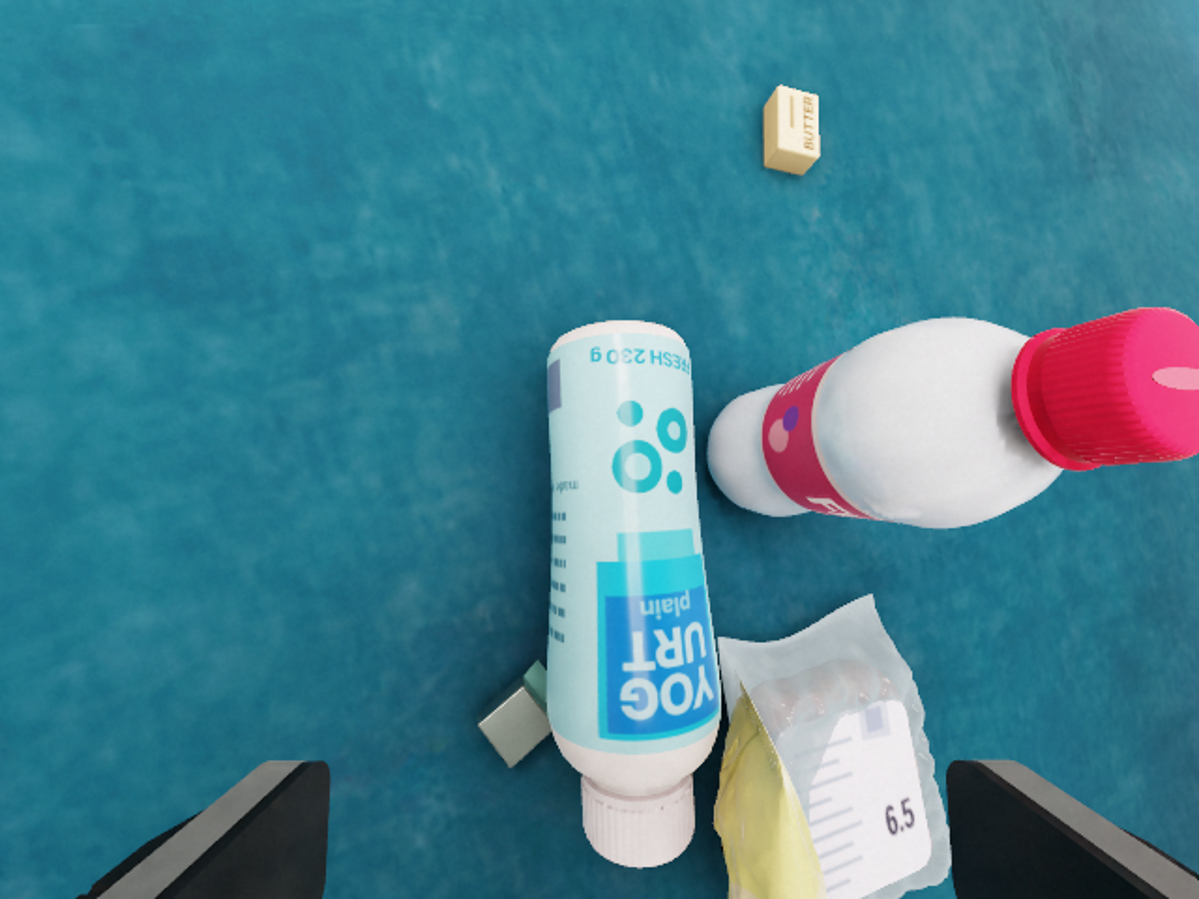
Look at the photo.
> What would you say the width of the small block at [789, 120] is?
2.9 centimetres
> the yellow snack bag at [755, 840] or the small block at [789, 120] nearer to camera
the yellow snack bag
